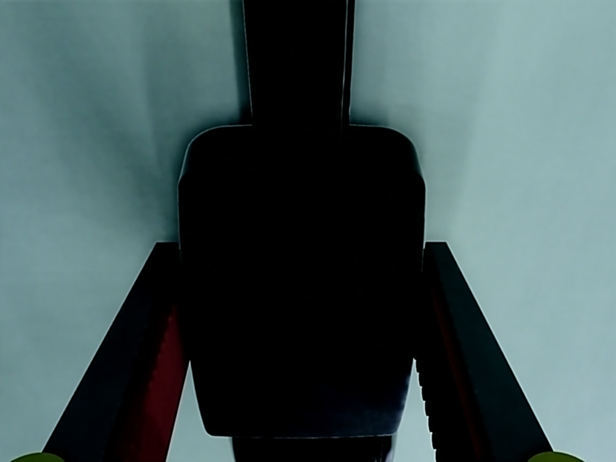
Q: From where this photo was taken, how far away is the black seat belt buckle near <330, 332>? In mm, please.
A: 119 millimetres.
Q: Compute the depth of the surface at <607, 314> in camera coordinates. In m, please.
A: 0.177 metres.
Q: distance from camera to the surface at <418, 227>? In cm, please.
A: 10.8 centimetres.
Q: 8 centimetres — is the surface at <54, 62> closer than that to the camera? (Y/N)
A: N.
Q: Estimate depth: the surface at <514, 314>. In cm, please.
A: 17.7 centimetres.
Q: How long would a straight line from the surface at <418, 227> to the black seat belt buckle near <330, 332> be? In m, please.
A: 0.028 metres.
